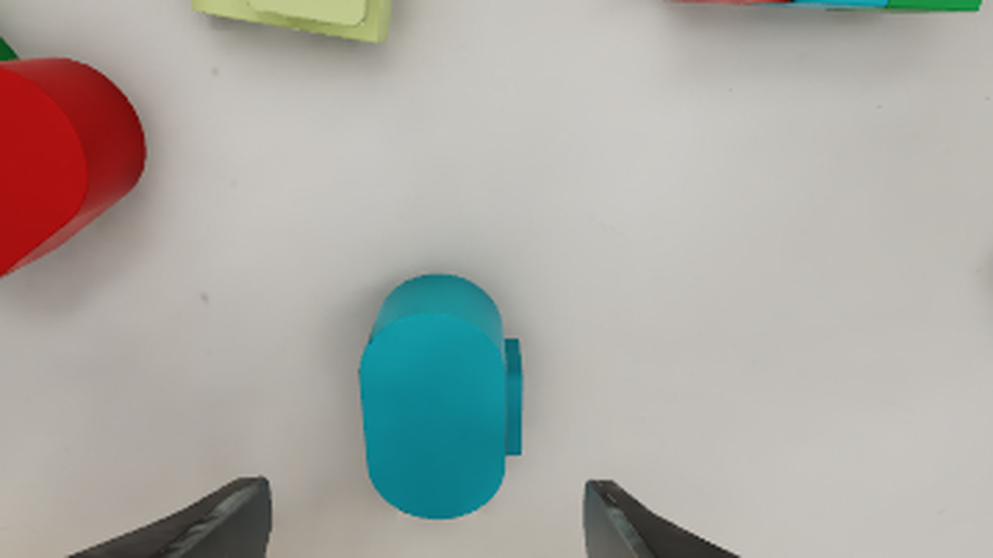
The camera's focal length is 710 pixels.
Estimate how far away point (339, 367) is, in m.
0.220
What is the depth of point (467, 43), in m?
0.180
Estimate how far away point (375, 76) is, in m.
0.184
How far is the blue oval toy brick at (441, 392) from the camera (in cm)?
20.1
